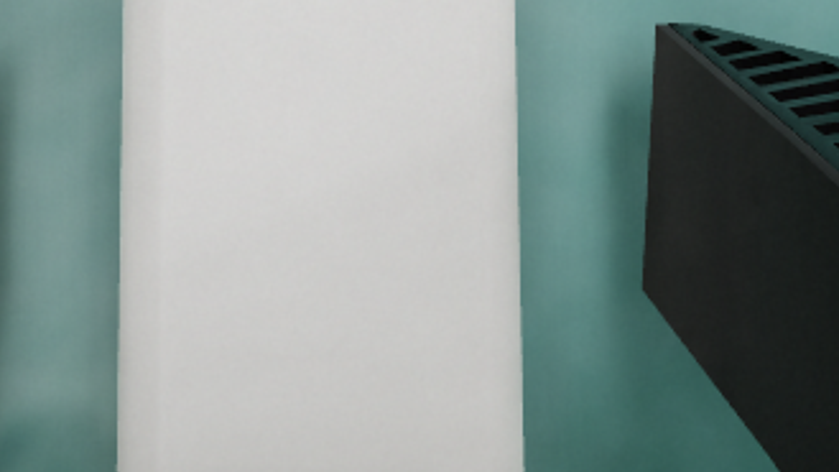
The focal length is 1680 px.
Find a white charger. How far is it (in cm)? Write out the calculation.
Location: (274, 31)
Endpoints: (122, 54), (514, 54)
Apparent size = 514 - 122 = 392 px
Physical size ≈ 3.8 cm
Distance from the camera = focal length * physical size / apparent size = 1680 * 3.8 / 392 = 16.3 cm
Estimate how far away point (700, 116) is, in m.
0.147
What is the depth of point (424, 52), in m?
0.162
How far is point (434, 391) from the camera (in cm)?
15.8
